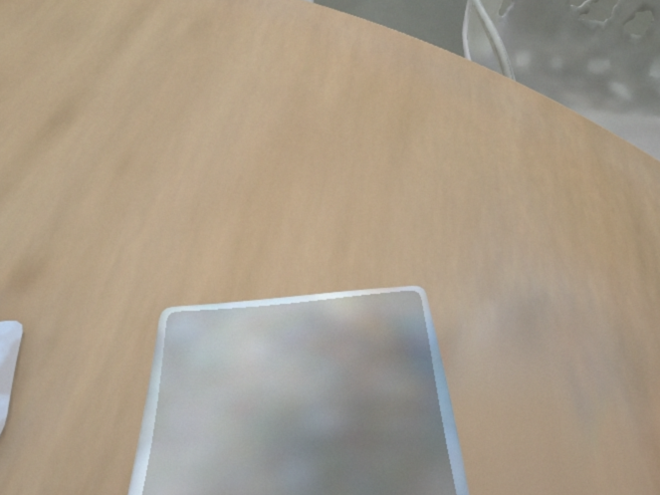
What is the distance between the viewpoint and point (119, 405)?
0.257m

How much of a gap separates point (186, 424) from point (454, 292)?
0.712 feet

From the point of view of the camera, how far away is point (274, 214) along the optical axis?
1.134 feet

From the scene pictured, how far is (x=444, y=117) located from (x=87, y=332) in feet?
0.801

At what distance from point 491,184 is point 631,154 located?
99 millimetres

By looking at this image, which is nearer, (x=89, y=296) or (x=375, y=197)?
(x=89, y=296)

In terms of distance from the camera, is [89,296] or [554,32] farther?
[554,32]

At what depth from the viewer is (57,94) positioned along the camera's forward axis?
394 millimetres

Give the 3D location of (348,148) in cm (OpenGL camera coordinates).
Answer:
(1.0, 5.2, -39.5)

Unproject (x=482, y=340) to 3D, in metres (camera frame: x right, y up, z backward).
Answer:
(0.062, -0.037, -0.306)

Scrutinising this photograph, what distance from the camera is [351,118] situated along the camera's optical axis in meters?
0.418

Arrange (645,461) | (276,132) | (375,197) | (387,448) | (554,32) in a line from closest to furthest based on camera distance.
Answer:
(387,448)
(645,461)
(375,197)
(276,132)
(554,32)

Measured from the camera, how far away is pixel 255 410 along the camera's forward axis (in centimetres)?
12.4

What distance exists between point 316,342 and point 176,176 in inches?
9.47

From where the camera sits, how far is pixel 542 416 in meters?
0.281

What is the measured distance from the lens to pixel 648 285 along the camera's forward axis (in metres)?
0.347

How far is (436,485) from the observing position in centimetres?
11.1

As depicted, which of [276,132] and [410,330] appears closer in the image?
[410,330]

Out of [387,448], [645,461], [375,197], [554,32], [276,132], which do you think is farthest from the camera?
[554,32]

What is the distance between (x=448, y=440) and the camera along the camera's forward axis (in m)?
0.116

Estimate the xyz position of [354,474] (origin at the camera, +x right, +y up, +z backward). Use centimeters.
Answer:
(0.4, -3.4, -11.4)

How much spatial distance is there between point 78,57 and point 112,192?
0.126 m
